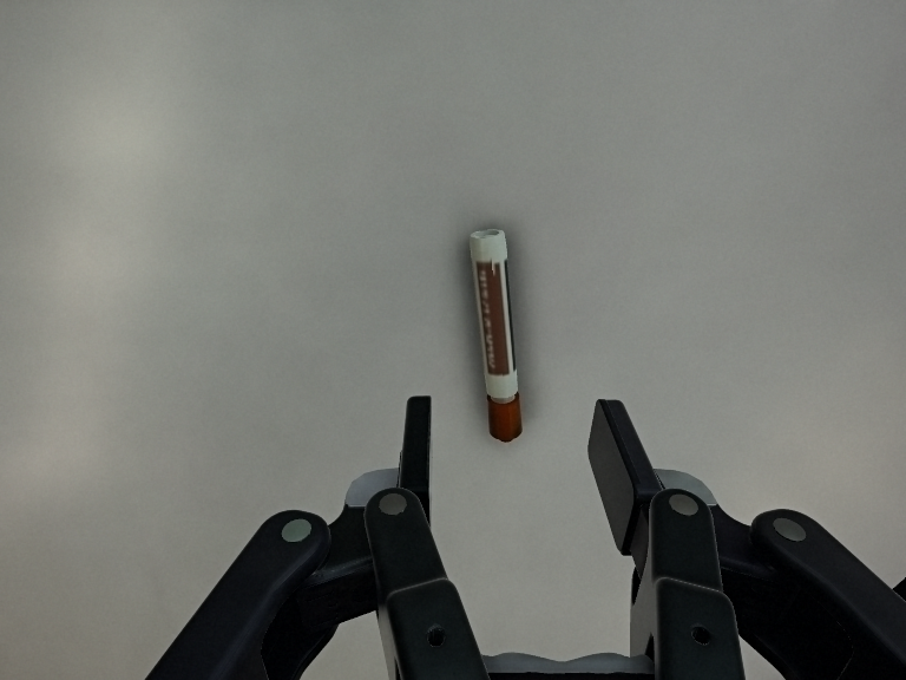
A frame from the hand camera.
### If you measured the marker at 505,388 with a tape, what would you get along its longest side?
0.093 meters

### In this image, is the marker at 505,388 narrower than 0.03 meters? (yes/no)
yes

